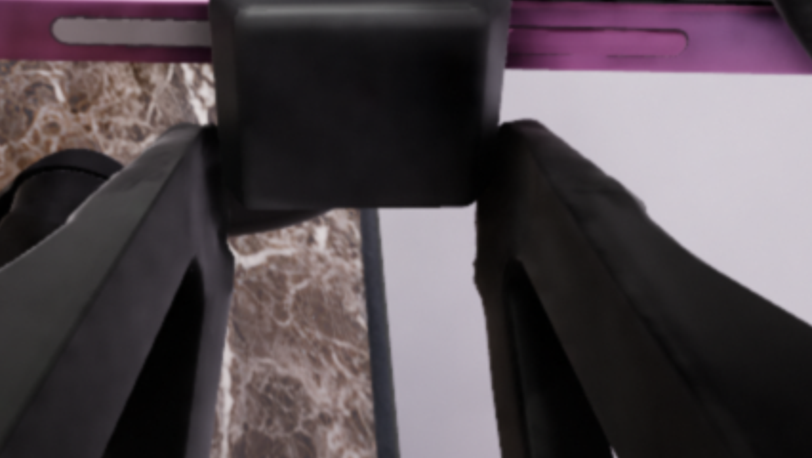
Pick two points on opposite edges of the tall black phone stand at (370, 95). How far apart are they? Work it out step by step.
Real span ~ 2.5 cm
Edge pixels: (215, 99), (501, 93)
Apparent span = sqrt((501 - 215)**2 + (99 - 93)**2) = 286 px
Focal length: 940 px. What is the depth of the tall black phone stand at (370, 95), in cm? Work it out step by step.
Distance = focal length * real span / apparent span = 940 * 2.5 / 286 = 8.2 cm
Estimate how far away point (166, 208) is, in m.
0.071
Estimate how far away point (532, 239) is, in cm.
7.7
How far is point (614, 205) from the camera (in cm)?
6.7
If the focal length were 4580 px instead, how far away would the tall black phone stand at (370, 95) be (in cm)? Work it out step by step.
Distance = focal length * real span / apparent span = 4580 * 2.5 / 286 = 40.0 cm
